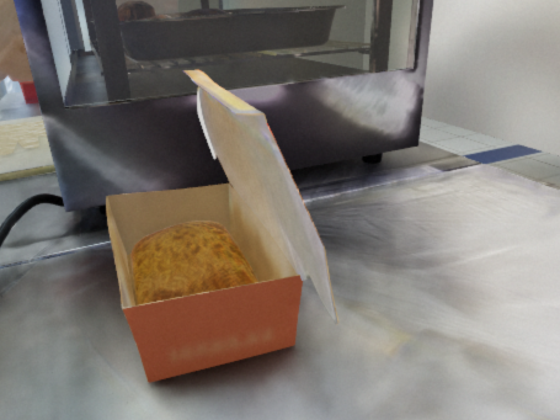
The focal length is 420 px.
### Nearer to camera: point (428, 210), or the cream cutting board at (32, 161)?
Point (428, 210)

### Give the depth of point (444, 349) relative to the camera.
30.1 cm

### Distance of point (26, 190) relative to the cream cutting board at (32, 161)?
8.9 cm

### Which sits further from the lens, point (5, 206) or point (492, 296)?
Point (5, 206)

### How far from the camera would you say point (467, 189) is?
53.9 cm

### which is deeper point (239, 120) or point (26, 190)
Point (26, 190)

### How far is point (492, 296) away from point (444, 349)?
8.0 cm

